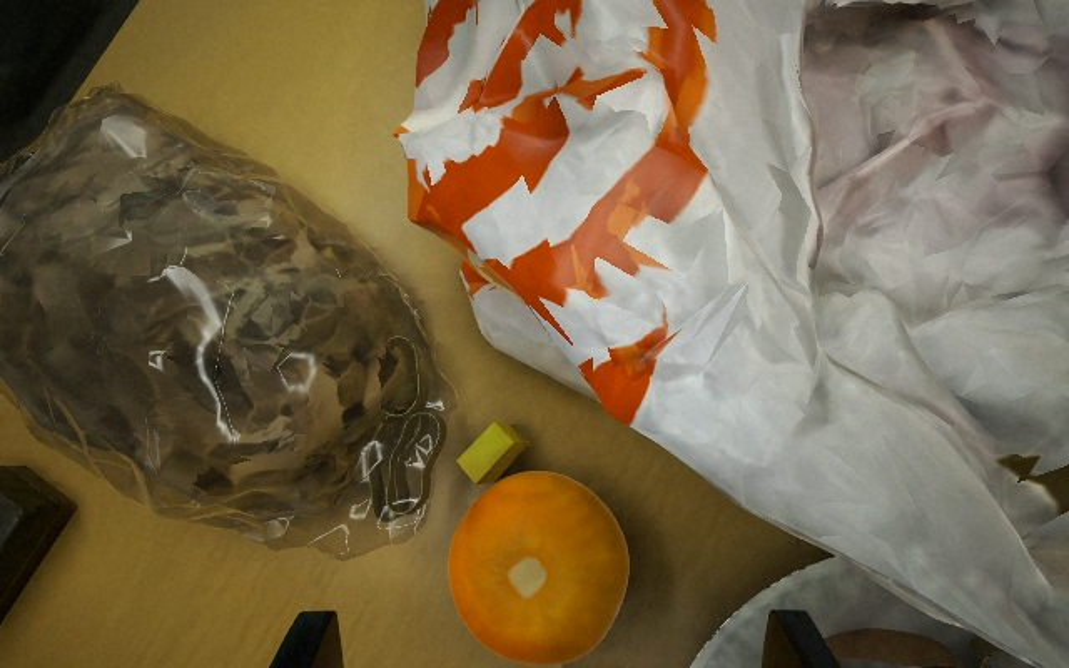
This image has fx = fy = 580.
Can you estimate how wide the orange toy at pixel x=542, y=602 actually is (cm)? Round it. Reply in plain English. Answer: The width of the orange toy at pixel x=542, y=602 is 7 cm.
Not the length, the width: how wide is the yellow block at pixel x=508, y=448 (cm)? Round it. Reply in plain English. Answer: Width-wise, the yellow block at pixel x=508, y=448 comes in at 3 cm.
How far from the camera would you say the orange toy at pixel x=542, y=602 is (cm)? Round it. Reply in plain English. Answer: The range from the camera to the orange toy at pixel x=542, y=602 is 22 cm.
